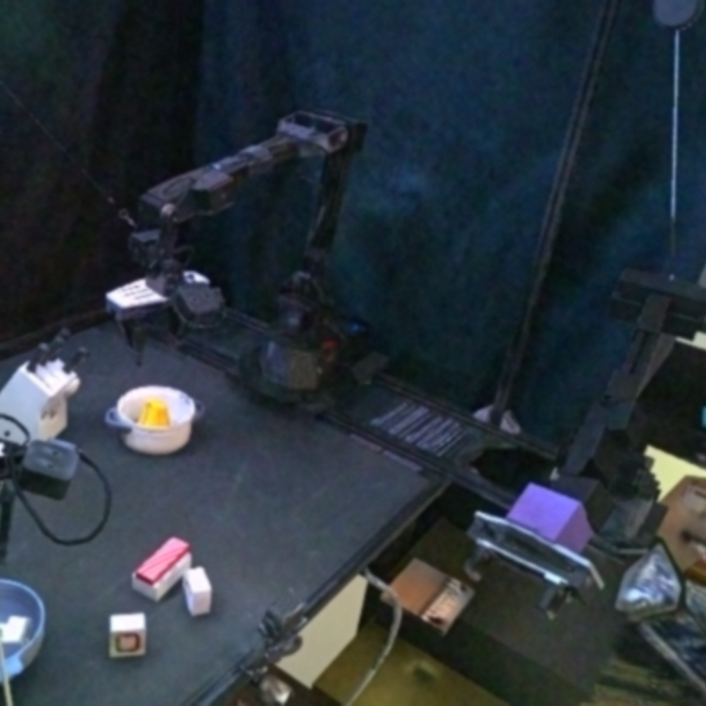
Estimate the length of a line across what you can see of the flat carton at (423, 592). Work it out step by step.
Physical size ~ 11.7 cm
Edges: (397, 577), (460, 614)
Apparent size = sqrt((460 - 397)**2 + (614 - 577)**2) = 73 px
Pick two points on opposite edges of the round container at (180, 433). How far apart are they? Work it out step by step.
Physical size ~ 12.4 cm
Edges: (121, 398), (188, 439)
Apparent size = sqrt((188 - 121)**2 + (439 - 398)**2) = 79 px
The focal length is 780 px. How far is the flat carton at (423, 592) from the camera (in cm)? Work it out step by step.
Distance from the camera = focal length * physical size / apparent size = 780 * 11.7 / 73 = 125.0 cm
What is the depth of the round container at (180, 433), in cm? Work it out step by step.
Distance from the camera = focal length * physical size / apparent size = 780 * 12.4 / 79 = 122.4 cm
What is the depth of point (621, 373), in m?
0.831
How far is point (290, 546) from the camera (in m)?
1.028
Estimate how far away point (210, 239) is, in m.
1.614
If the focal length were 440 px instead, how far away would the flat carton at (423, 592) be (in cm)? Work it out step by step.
Distance from the camera = focal length * physical size / apparent size = 440 * 11.7 / 73 = 70.5 cm
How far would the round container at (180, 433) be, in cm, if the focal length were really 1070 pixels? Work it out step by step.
Distance from the camera = focal length * physical size / apparent size = 1070 * 12.4 / 79 = 167.9 cm
